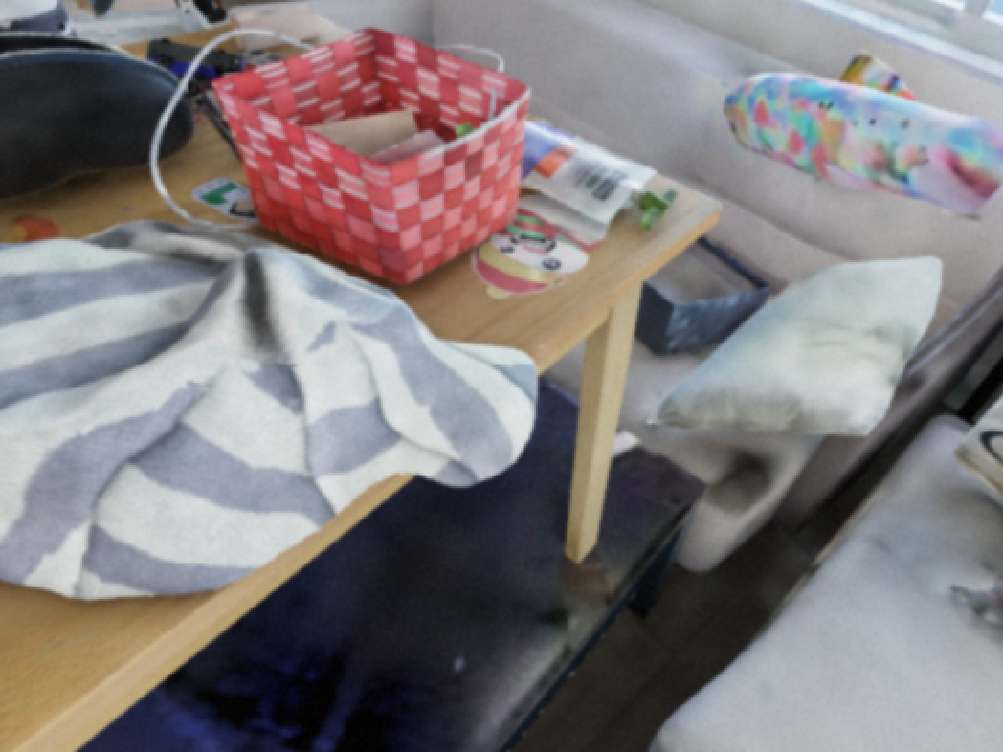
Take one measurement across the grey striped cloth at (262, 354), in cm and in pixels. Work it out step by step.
True size ≈ 13.2 cm
Opposite edges: (262, 239), (262, 565)
Size in the image = 565 - 239 = 326 px
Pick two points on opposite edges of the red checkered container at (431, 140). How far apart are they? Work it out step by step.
True size ≈ 17.4 cm
Opposite edges: (252, 201), (528, 108)
Size in the image = sqrt((528 - 252)^2 + (201 - 108)^2) = 291 px
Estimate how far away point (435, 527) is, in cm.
87.7
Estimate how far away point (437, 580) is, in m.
0.825
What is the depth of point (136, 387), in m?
0.228
